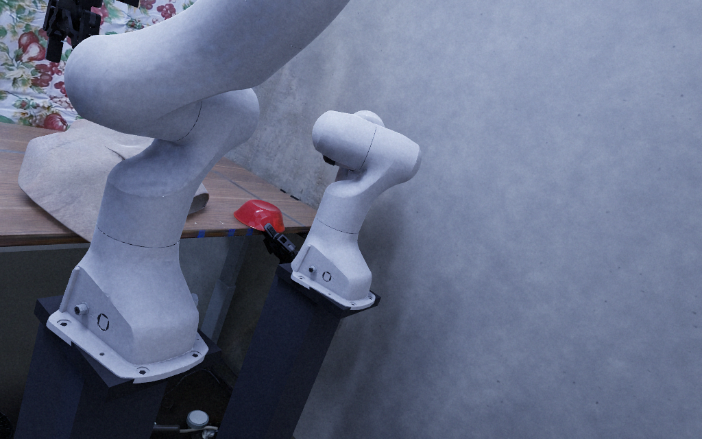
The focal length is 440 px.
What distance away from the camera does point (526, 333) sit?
1284 mm

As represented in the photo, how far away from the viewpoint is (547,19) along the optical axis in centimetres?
126.0

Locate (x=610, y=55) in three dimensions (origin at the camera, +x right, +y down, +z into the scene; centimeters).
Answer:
(68.9, -43.6, 117.3)

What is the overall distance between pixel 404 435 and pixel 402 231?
2.268 feet

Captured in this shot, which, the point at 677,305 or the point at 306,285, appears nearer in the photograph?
the point at 306,285

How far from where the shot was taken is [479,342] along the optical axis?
4.464 feet

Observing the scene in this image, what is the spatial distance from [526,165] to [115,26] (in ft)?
4.505

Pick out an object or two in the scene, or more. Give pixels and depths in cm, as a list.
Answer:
- red bowl [253,209]: 128.1 cm

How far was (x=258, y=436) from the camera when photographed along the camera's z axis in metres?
1.102

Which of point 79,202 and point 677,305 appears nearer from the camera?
point 79,202

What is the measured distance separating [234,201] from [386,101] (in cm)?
62.9

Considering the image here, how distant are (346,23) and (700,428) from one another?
1.613 meters

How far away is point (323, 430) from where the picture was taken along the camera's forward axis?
1.694m

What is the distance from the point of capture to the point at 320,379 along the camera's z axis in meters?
1.704

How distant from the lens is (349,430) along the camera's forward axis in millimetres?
1626

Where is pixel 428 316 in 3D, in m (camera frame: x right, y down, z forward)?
(0.254, 0.320, 1.457)

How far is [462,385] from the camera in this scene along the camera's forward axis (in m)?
1.390
